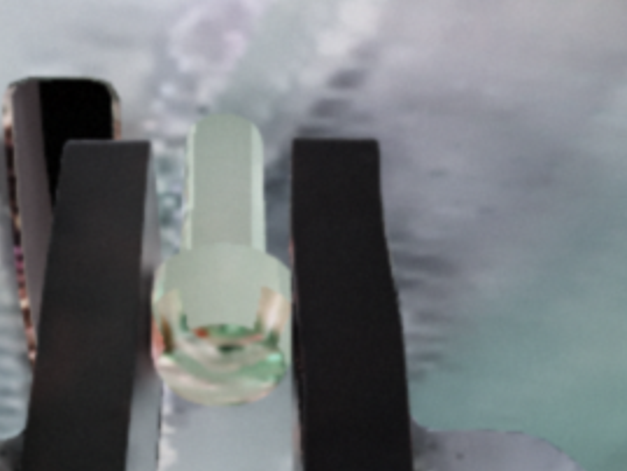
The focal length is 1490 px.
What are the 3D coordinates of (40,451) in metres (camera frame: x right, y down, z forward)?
(-0.017, 0.013, 0.093)

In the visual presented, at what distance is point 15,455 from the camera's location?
96 mm

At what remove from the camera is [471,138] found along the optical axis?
133 millimetres

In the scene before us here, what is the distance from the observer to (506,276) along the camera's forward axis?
0.478ft

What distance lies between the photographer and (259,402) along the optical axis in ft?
0.519

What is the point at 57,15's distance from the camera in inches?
4.78

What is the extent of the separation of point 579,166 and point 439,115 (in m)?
0.015

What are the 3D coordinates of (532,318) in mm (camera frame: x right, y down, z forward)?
(22, 8, 150)

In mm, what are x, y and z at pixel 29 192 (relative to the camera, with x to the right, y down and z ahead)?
(-28, -4, 146)

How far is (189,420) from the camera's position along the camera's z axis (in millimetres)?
160

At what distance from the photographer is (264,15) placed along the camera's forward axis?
122 millimetres

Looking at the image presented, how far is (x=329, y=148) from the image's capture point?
11.3 cm

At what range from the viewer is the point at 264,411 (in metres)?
0.159
